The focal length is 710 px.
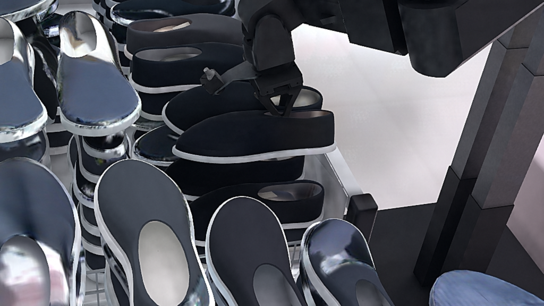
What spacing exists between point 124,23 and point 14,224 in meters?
0.73

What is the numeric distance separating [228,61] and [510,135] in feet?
1.86

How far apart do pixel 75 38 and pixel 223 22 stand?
0.29m

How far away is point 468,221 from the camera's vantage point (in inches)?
59.67

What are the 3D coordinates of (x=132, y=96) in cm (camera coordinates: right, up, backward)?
(-18.9, 7.6, -95.9)

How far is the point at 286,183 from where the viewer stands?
116.2 centimetres

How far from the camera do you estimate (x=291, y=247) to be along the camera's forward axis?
3.894 ft

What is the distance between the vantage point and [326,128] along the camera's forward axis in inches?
41.93

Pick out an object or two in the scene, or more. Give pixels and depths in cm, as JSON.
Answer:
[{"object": "dark grey slipper", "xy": [125, 211], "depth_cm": 71.6}]

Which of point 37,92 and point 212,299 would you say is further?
point 37,92

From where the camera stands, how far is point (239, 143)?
100.4cm

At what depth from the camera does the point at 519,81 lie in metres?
1.31

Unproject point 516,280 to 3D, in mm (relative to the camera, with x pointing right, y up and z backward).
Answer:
(622, -325, -1800)

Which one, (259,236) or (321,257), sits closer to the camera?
(259,236)

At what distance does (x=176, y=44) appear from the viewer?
1241 millimetres

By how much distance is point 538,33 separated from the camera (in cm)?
124.5

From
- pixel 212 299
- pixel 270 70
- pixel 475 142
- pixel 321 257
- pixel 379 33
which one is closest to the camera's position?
pixel 212 299

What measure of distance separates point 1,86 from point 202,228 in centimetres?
35.9
